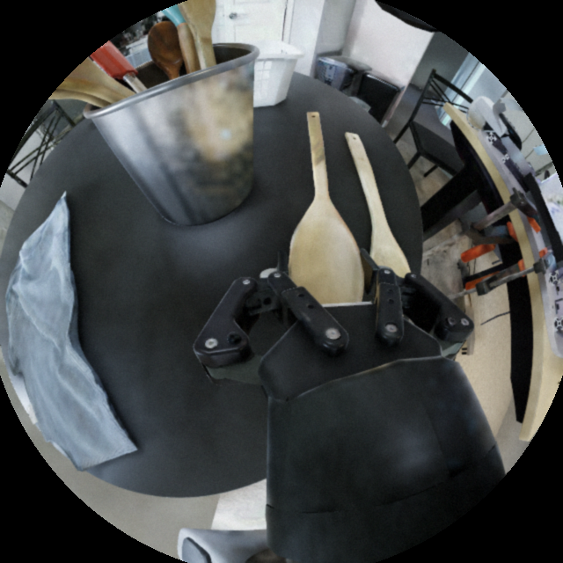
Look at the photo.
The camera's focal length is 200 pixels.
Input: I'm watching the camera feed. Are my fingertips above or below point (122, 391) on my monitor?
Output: above
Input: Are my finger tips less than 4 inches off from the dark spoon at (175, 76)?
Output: no
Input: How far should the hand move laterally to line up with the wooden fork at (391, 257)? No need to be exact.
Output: right: 4 inches
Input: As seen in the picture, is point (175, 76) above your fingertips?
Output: yes
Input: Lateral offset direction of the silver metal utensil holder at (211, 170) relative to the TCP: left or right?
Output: left
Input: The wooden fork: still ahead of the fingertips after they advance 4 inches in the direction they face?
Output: no
